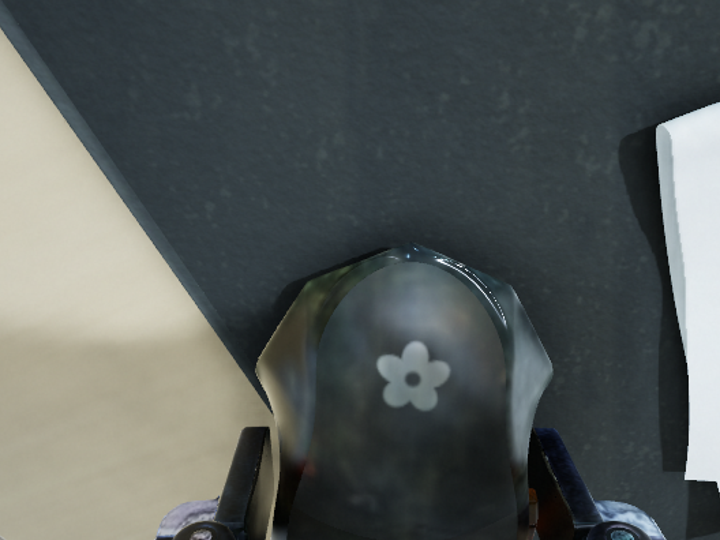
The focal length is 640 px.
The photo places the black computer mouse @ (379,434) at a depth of 12.4 centimeters.
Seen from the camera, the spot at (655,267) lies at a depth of 15.6 centimeters.
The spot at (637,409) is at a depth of 18.0 centimeters.
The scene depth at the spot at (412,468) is 12.5 centimeters.
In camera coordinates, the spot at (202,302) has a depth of 16.0 centimeters.
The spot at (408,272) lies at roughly 13.2 centimeters from the camera.
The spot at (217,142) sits 13.8 centimeters from the camera.
